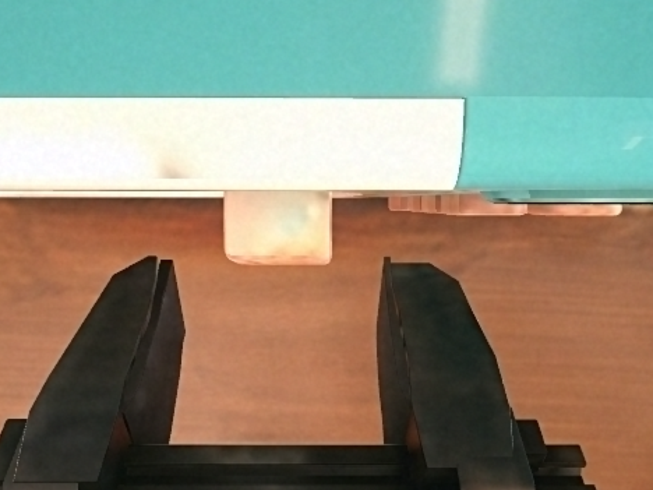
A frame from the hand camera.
Looking through the camera, the surface at (214, 240) is about 23.4 cm away.
In camera coordinates, the surface at (50, 247) has a depth of 23.2 cm.
Measured from the camera, the closer of the surface at (109, 32) and the surface at (219, 455) is the surface at (109, 32).
The depth at the surface at (69, 56) is 7.8 cm.
